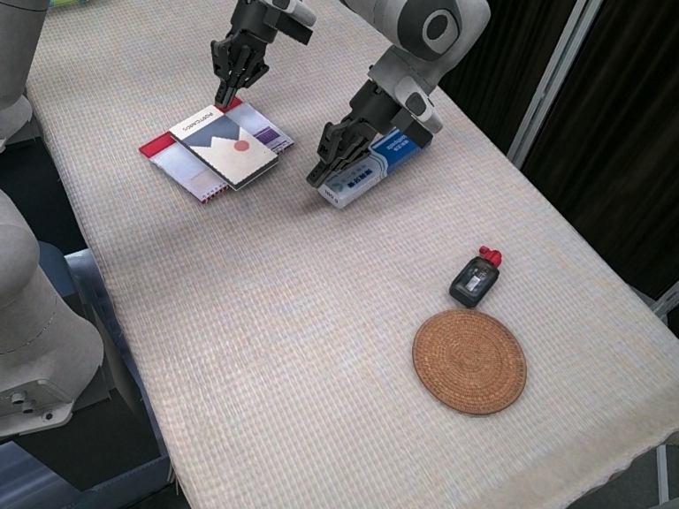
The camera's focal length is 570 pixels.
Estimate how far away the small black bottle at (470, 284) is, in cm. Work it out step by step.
Physical span: about 8.0 cm
Opposite edges: (458, 301), (490, 261)
Span in the image = sqrt((490 - 458)^2 + (301 - 261)^2) = 51 px
Distance = focal length * physical span / span in the image = 570 * 8.0 / 51 = 89.4 cm
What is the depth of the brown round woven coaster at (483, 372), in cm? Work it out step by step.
Physical span: about 16.0 cm
Opposite edges: (428, 319), (512, 403)
Span in the image = sqrt((512 - 428)^2 + (403 - 319)^2) = 119 px
Distance = focal length * physical span / span in the image = 570 * 16.0 / 119 = 76.6 cm
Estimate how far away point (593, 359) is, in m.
0.826
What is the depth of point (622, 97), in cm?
129.1
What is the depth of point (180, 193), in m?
0.940
